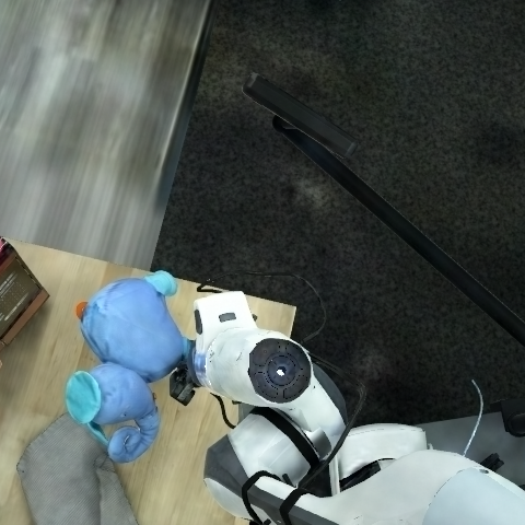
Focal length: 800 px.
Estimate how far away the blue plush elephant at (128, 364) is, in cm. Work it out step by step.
True size ~ 25.8 cm
Opposite edges: (116, 462), (139, 277)
Apparent size = sqrt((139 - 116)**2 + (462 - 277)**2) = 186 px
Distance = focal length * true size / apparent size = 800 * 25.8 / 186 = 111.0 cm
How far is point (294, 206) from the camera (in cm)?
229.8
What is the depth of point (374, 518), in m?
0.735
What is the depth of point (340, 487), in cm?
136.2
